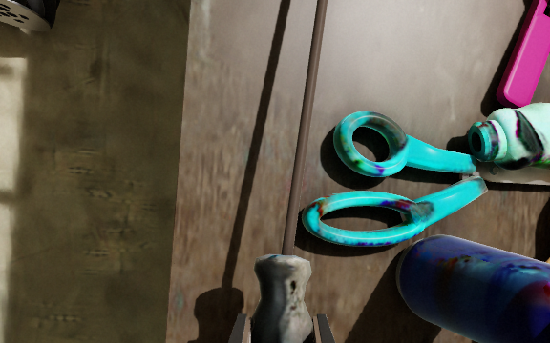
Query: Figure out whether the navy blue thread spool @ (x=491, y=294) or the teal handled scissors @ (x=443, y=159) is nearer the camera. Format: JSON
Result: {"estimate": "navy blue thread spool"}
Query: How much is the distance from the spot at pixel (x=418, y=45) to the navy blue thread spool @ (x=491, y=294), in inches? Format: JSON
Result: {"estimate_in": 6.3}
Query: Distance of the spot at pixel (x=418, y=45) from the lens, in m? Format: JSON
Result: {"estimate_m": 0.284}
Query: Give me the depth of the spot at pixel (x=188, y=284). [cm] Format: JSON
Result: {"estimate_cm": 25.2}
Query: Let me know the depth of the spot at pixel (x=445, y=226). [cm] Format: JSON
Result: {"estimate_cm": 28.2}
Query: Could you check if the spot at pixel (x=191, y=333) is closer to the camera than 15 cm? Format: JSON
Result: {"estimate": false}
